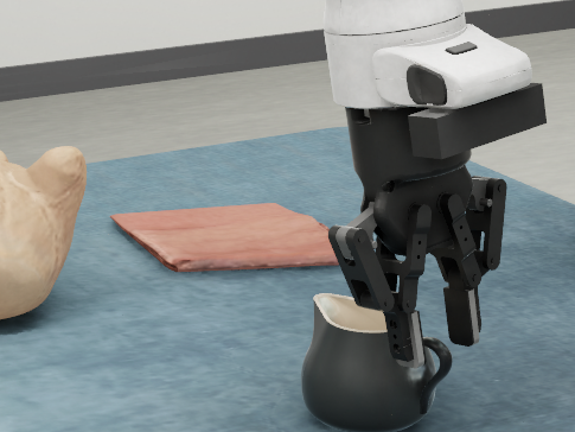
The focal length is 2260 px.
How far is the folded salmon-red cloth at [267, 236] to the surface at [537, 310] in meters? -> Around 0.26 m, point to point.
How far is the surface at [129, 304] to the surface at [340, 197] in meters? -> Around 0.34 m, point to point.
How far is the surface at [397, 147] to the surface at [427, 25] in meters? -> Around 0.08 m, point to point.
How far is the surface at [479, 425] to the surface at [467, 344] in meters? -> Around 0.07 m, point to point.
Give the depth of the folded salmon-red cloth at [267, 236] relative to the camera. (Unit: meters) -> The depth is 1.87 m.
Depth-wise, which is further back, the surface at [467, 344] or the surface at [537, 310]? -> The surface at [537, 310] is more distant.
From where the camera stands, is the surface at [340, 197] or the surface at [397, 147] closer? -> That's the surface at [397, 147].
